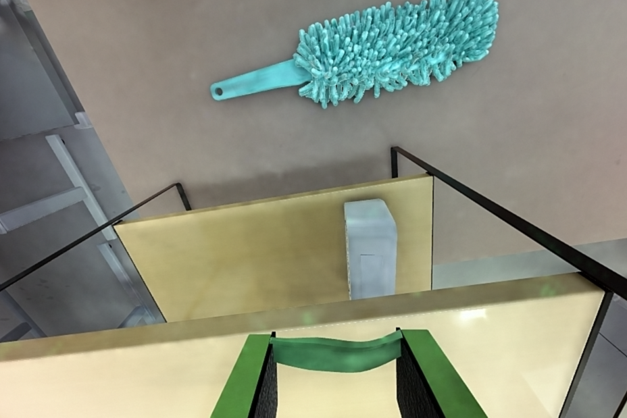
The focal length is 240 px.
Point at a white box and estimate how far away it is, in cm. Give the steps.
Location: (361, 223)
Edges: (346, 250), (396, 247)
Span in pixels = sqrt((396 - 346)^2 + (250 - 247)^2) = 50 px
True span ≈ 4.7 cm
Depth = focal length * true span / span in pixels = 240 * 4.7 / 50 = 22.6 cm
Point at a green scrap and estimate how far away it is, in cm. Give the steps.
Location: (337, 351)
Edges: (273, 357), (400, 349)
Span in pixels = sqrt((400 - 273)^2 + (357 - 349)^2) = 127 px
True span ≈ 3.4 cm
Depth = focal length * true span / span in pixels = 240 * 3.4 / 127 = 6.4 cm
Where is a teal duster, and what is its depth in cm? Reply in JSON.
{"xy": [401, 36], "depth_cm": 31.0}
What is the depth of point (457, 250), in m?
0.50
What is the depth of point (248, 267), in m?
0.32
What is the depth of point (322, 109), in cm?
39.8
